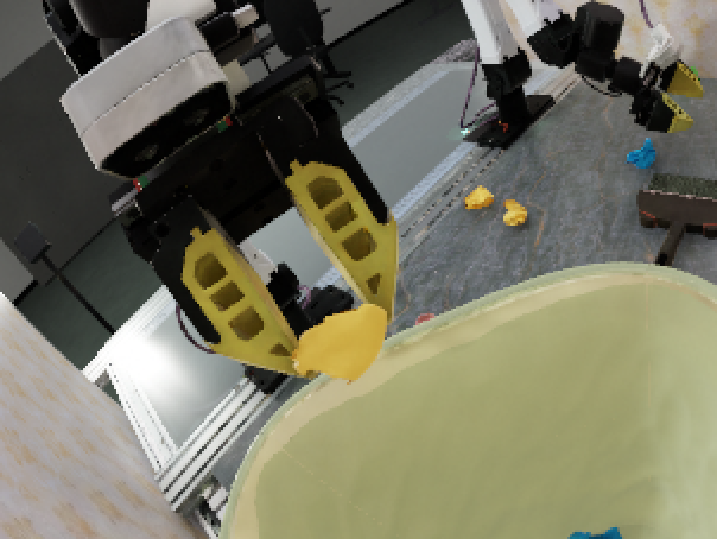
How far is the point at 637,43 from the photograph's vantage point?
3.032 ft

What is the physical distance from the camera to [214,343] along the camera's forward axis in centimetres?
17.3

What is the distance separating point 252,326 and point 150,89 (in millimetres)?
101

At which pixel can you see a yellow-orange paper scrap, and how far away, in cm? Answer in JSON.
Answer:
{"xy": [350, 359], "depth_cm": 16.5}

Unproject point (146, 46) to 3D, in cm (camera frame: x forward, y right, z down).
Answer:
(11.4, -5.6, -5.6)

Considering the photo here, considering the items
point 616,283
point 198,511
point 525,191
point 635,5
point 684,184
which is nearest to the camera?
point 616,283

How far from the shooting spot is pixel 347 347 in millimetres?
165

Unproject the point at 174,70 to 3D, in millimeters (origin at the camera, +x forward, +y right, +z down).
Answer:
(116, -48, -49)

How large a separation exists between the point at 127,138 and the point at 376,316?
94 mm

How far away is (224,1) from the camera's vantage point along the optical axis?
5.07 inches

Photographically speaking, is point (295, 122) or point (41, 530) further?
point (41, 530)

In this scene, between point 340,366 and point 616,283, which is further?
point 616,283

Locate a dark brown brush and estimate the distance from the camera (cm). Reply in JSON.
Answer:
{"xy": [713, 212], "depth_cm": 53.9}

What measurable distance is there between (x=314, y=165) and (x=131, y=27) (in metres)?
0.104

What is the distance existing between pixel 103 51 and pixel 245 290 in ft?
0.523

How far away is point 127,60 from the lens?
0.372ft

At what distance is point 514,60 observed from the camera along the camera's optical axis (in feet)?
2.759

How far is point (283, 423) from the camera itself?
240 mm

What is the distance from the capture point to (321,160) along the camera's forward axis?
0.176m
